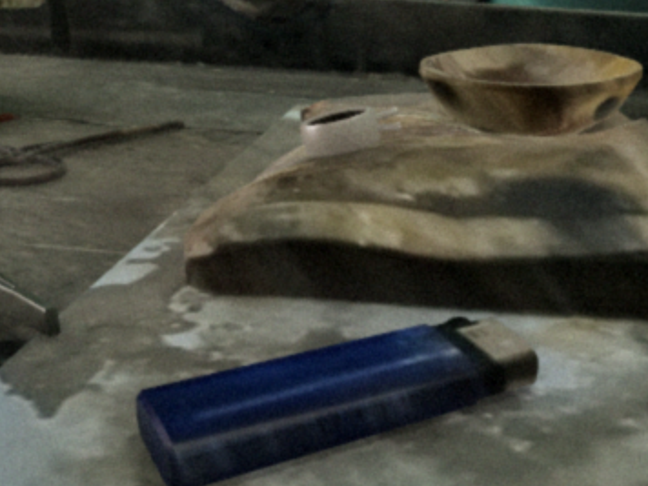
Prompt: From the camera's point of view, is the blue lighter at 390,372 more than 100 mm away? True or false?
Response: true

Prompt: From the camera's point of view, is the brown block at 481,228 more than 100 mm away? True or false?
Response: true

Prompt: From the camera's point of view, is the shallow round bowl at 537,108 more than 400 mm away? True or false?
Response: false

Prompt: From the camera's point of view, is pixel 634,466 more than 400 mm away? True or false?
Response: false

